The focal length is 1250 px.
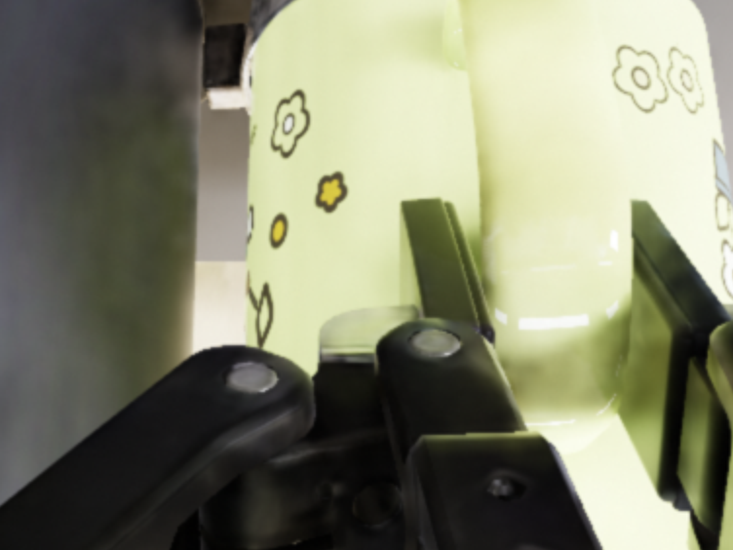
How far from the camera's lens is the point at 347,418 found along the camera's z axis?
0.124m

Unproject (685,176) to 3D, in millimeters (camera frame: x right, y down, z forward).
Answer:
(48, -15, 196)

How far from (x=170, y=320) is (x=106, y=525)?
12.4cm

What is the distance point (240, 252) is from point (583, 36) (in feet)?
0.892

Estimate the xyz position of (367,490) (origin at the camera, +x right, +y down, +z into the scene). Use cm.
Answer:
(0.0, 2.2, 13.0)

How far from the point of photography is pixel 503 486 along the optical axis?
9.9 centimetres

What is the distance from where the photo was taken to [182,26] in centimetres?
24.7

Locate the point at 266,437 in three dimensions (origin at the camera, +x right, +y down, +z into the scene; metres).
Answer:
(-0.009, 0.015, 0.115)

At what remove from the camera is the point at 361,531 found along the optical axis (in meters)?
0.125

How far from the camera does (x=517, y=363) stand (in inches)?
5.81

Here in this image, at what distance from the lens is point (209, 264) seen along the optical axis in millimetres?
533

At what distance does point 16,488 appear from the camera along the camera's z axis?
184 millimetres

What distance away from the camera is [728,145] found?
35.9 centimetres

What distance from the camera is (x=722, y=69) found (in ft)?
1.055
